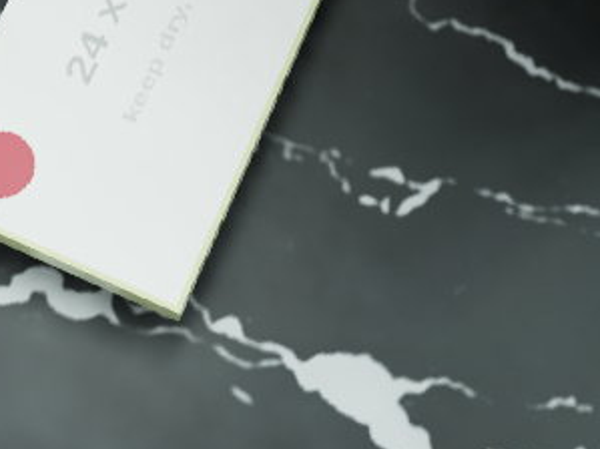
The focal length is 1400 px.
depth of the surface at (458, 403) ... 25.1 cm.
spatial distance the surface at (127, 125) to the surface at (285, 343) ... 4.9 cm.
the surface at (285, 343) depth ... 24.9 cm.
the surface at (127, 125) distance to camera ... 23.1 cm.
estimated depth of the surface at (446, 85) ... 25.8 cm.
Distance (the surface at (406, 413), the surface at (370, 279)) ... 2.4 cm.
camera-to-surface at (223, 25) distance ... 23.5 cm.
the surface at (370, 279) distance to camera ... 25.2 cm.
